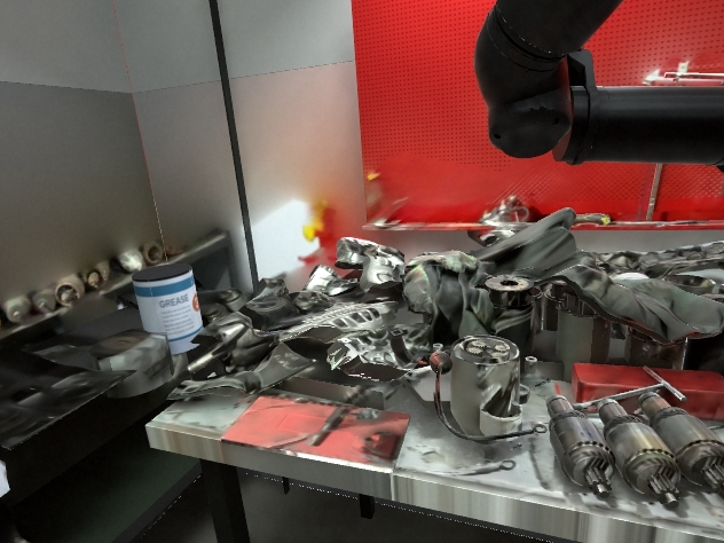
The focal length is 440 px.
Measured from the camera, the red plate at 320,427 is 62 centimetres away.
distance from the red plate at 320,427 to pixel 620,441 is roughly 38 centimetres
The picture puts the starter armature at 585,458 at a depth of 47 centimetres.
